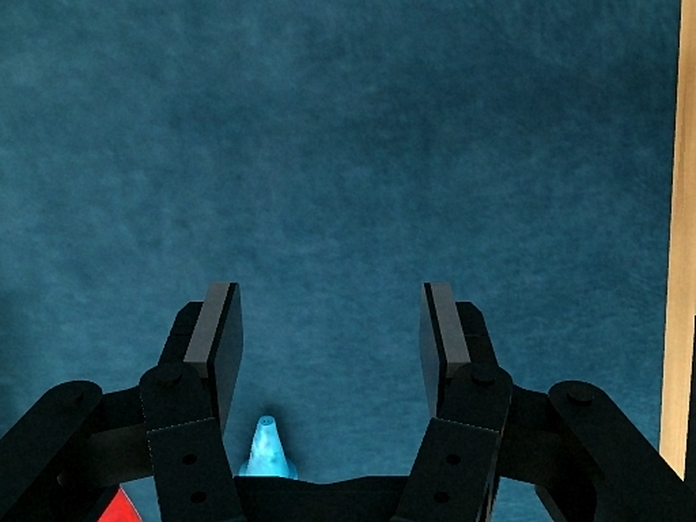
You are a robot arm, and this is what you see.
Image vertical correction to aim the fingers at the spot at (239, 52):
up
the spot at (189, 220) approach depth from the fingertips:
0.149 meters
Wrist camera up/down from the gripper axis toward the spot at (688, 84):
up
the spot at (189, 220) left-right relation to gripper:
left
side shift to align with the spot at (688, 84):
0.147 meters right
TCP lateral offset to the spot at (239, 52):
0.040 meters left
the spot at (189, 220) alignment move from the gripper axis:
0.067 meters left, 0.042 meters down
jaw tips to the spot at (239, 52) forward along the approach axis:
0.151 meters
